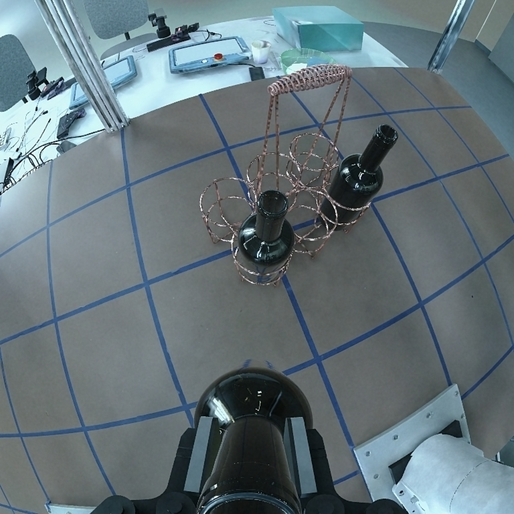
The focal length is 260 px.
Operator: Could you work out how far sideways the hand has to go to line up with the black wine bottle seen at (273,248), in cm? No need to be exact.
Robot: right: 2 centimeters
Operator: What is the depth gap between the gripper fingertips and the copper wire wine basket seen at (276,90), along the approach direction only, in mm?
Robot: approx. 159 millimeters
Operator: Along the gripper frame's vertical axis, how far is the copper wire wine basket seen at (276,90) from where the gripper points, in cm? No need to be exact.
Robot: up: 18 centimeters
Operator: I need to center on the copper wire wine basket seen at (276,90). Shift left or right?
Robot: right
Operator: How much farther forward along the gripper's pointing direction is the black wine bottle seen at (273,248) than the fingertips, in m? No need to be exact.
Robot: approx. 0.22 meters
